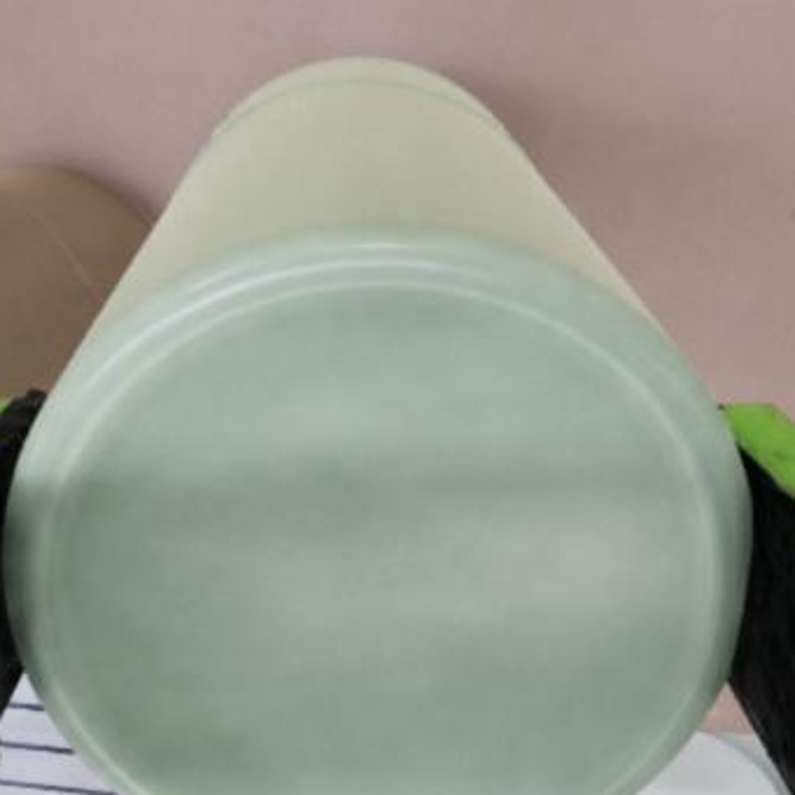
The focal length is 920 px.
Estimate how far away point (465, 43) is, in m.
0.265
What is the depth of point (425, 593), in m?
0.081
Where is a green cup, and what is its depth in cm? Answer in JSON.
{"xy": [383, 374], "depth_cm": 7.4}
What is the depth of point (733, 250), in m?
0.273
